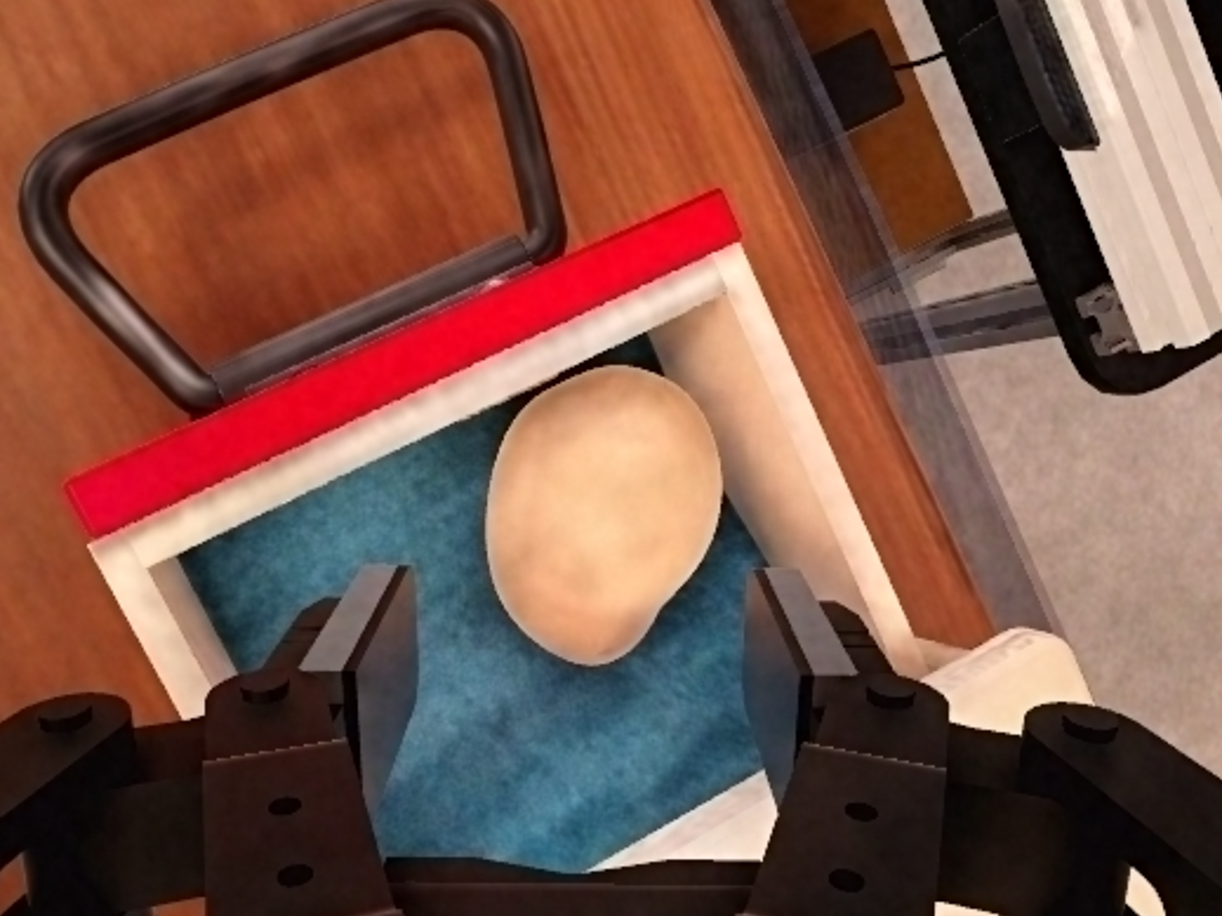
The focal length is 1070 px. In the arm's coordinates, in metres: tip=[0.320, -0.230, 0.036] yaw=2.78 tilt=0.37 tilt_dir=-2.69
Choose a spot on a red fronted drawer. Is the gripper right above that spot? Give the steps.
Red fronted drawer: at (354, 375)
Where the gripper would land: (540, 612)
Offset right in the picture ≈ -0.031 m
Offset up in the picture ≈ 0.037 m
Picture right, in the arm's axes = (cos(yaw), sin(yaw)) = (cos(2.78), sin(2.78)) = (-0.935, 0.354)
Picture up, in the arm's axes = (-sin(yaw), cos(yaw)) = (-0.354, -0.935)
Move = offset right × picture right + offset up × picture up = -0.031 × (-0.935, 0.354) + 0.037 × (-0.354, -0.935) = (0.016, -0.046) m
Target = tip + move = (0.320, -0.230) + (0.016, -0.046) = (0.336, -0.276) m
Distance to move = √(0.016² + (-0.046)²) = 0.049 m
Lined up (within 0.02 m)? 0.049 ≥ 0.02, so no
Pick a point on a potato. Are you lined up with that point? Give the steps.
Potato: at (636, 476)
Where the gripper would land: (540, 612)
Offset right in the picture ≈ 0.016 m
Offset up in the picture ≈ 0.023 m
Picture right, in the arm's axes = (cos(yaw), sin(yaw)) = (cos(2.78), sin(2.78)) = (-0.935, 0.354)
Picture up, in the arm's axes = (-sin(yaw), cos(yaw)) = (-0.354, -0.935)
Move = offset right × picture right + offset up × picture up = 0.016 × (-0.935, 0.354) + 0.023 × (-0.354, -0.935) = (-0.023, -0.016) m
Target = tip + move = (0.320, -0.230) + (-0.023, -0.016) = (0.297, -0.246) m
Distance to move = √((-0.023)² + (-0.016)²) = 0.028 m
Lined up (within 0.02 m)? 0.028 ≥ 0.02, so no
